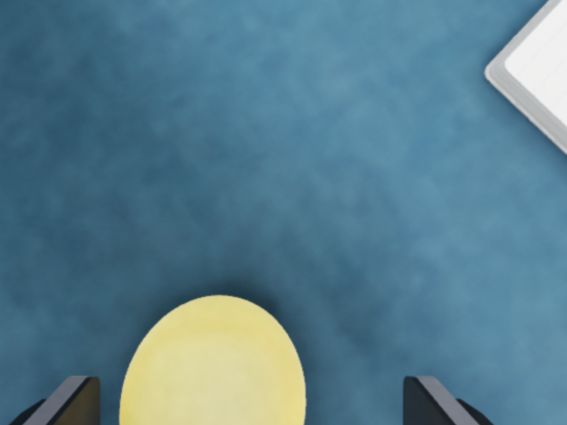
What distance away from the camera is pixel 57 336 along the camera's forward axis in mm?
109

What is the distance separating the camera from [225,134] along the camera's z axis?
0.110 metres

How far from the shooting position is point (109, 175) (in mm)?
107

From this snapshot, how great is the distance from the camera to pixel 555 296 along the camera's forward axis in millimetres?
127

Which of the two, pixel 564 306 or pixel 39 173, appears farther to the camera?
pixel 564 306

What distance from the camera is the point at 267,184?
11.3cm

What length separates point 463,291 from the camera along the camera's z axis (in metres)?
0.124

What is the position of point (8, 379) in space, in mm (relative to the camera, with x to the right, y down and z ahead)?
(-102, 61, 108)

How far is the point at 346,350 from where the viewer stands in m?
0.121

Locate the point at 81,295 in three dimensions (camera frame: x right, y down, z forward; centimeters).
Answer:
(-7.6, 3.0, 10.9)

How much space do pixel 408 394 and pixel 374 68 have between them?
107 millimetres

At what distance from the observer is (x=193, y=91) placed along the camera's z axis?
0.354 feet

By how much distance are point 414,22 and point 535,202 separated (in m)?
0.082

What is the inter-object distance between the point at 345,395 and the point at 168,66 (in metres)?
0.139

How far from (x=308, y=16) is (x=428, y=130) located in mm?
63

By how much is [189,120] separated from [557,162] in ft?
0.458

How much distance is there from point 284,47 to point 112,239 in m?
0.097

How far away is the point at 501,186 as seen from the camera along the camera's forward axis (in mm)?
123

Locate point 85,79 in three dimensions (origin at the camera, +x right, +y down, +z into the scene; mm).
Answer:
(-76, -51, 103)
